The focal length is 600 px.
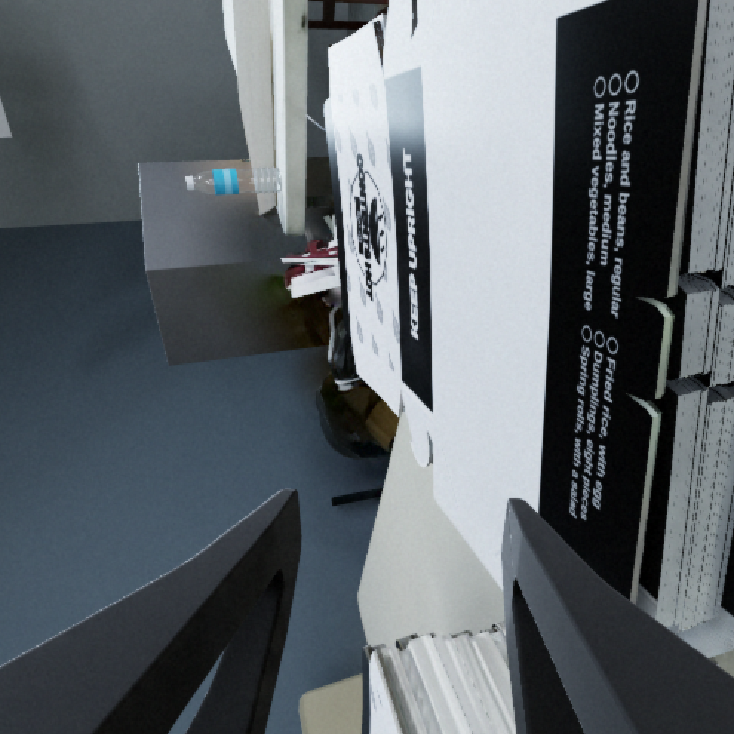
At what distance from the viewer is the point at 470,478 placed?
0.271 meters

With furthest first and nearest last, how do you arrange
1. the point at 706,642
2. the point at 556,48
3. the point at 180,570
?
the point at 706,642, the point at 556,48, the point at 180,570

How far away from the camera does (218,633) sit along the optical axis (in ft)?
0.246

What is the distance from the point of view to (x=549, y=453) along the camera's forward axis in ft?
0.656

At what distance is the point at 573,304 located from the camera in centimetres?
17.4

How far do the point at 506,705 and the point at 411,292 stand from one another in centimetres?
23.7

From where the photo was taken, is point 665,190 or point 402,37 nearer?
point 665,190

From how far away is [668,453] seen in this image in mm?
151

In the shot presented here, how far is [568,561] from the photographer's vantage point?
0.082m

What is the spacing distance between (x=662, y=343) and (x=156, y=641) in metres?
0.125

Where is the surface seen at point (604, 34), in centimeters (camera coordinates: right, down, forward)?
(5.8, -8.0, 14.3)

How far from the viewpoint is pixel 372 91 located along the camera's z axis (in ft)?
1.047

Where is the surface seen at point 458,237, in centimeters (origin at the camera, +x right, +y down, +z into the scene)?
(3.8, -5.3, 24.6)

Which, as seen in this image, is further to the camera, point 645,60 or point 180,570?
point 645,60

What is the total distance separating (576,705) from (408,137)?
0.262m

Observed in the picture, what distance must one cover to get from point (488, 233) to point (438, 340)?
0.077m

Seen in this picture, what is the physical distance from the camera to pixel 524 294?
202 millimetres
